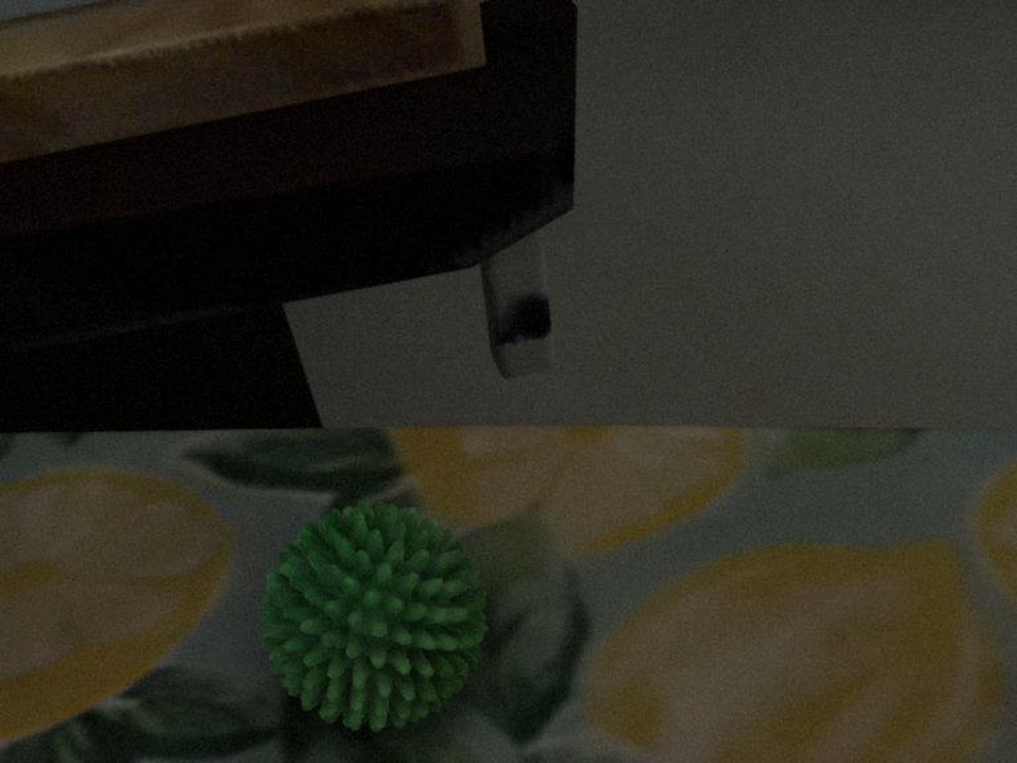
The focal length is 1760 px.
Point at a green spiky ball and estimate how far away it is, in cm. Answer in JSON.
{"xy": [364, 576], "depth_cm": 29.1}
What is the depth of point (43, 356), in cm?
123.0
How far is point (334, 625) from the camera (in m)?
0.29
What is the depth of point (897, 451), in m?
0.36
